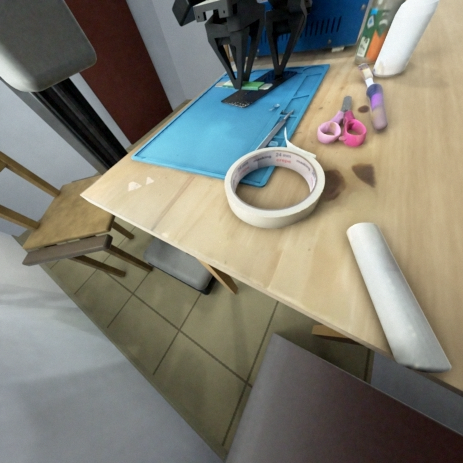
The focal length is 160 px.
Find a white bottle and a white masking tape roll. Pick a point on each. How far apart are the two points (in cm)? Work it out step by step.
White bottle: at (411, 25), depth ≈ 21.9 cm
White masking tape roll: at (232, 180), depth ≈ 17.3 cm
Gap across the image ≈ 33.4 cm
Depth gap = 21.9 − 17.3 = 4.6 cm
Distance = √(gap across the image² + depth gap²) = √(33.4² + 4.6²) = 33.7 cm
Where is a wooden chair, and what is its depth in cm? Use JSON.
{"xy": [90, 222], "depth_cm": 67.6}
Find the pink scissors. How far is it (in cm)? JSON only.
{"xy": [347, 113], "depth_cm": 21.8}
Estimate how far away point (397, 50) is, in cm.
23.9
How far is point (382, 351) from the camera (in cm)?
10.3
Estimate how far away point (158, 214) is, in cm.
19.8
